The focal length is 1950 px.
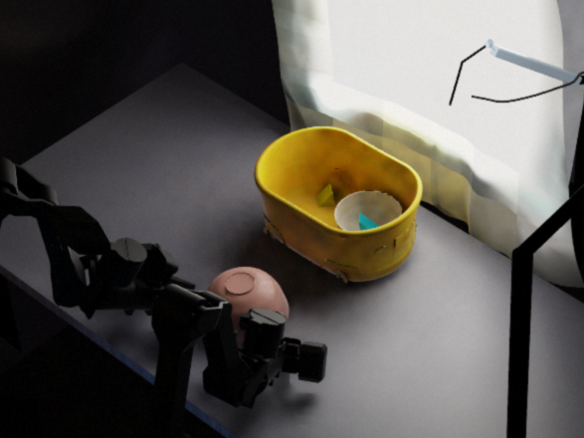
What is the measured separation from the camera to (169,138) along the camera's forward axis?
3.669 meters

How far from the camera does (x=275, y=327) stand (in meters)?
3.030

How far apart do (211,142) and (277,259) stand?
345mm

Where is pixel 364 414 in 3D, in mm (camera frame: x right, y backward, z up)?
(117, -3139, -314)

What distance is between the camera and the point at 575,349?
3.218 meters

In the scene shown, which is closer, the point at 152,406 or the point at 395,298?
the point at 152,406

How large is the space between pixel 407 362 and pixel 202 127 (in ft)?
2.361

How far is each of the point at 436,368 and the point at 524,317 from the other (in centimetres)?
114.6

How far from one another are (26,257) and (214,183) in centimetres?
37.2

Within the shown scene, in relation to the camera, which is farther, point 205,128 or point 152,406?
point 205,128

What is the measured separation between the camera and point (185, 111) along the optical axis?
3.725m

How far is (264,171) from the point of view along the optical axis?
341.7 cm

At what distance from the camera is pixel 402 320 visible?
3289mm

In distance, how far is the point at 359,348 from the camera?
10.648 ft

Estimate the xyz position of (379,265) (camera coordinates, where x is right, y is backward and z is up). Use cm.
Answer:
(14.9, -332.5, -7.9)

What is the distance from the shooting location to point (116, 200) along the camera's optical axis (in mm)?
3550

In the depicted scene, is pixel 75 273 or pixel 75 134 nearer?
pixel 75 273
